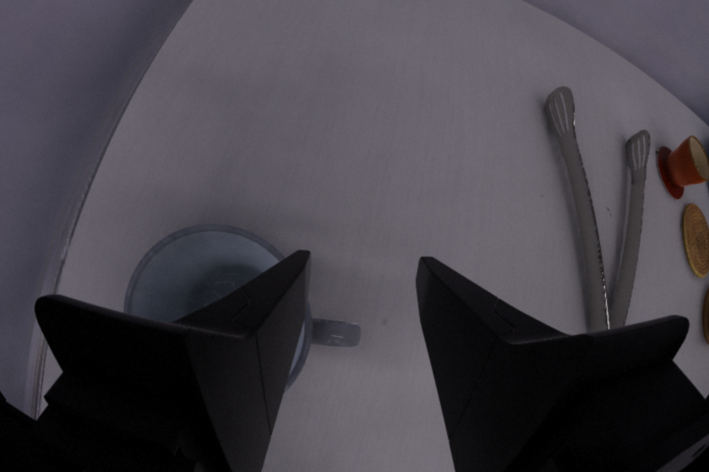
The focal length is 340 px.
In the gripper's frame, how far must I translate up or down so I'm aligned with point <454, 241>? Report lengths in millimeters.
58 millimeters down
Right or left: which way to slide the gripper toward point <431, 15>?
right
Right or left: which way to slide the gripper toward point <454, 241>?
right
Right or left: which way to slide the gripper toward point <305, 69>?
left
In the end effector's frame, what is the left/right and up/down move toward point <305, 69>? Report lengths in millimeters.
45 millimeters to the left; 71 millimeters up
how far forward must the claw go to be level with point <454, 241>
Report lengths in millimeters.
approx. 136 millimeters
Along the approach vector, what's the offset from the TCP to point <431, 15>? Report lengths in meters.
approx. 0.287 meters
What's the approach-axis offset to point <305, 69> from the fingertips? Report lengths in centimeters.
approx. 21.2 centimeters
